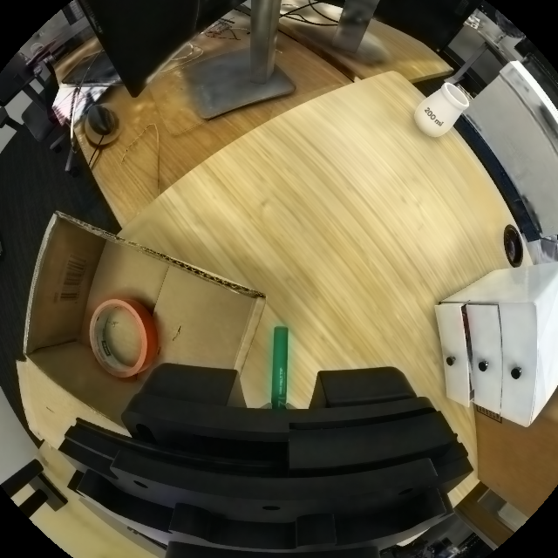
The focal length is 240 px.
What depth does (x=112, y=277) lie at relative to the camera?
0.25 metres

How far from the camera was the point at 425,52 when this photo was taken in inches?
16.89

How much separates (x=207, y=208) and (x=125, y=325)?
179 millimetres

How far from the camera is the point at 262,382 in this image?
0.883 feet

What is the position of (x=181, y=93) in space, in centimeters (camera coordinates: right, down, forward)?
(-20.5, -39.1, 36.8)

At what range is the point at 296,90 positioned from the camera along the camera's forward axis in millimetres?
398

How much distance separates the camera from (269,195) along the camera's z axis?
11.22 inches

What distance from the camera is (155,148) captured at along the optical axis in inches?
14.38

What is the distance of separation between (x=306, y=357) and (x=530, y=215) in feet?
2.69

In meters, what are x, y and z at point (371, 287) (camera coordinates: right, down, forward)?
(0.118, 0.011, 0.288)

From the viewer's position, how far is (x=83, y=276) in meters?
0.23

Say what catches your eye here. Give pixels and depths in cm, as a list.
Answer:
- computer monitor (243, 87): 38.0 cm
- white container (435, 118): 27.1 cm
- white box (523, 351): 15.2 cm

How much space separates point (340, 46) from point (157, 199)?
57.9cm

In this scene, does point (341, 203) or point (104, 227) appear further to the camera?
point (104, 227)

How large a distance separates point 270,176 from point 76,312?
1.023 feet

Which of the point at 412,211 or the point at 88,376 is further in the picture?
the point at 412,211

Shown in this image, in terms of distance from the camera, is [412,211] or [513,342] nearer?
[513,342]

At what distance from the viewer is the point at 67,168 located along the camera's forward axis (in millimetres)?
917
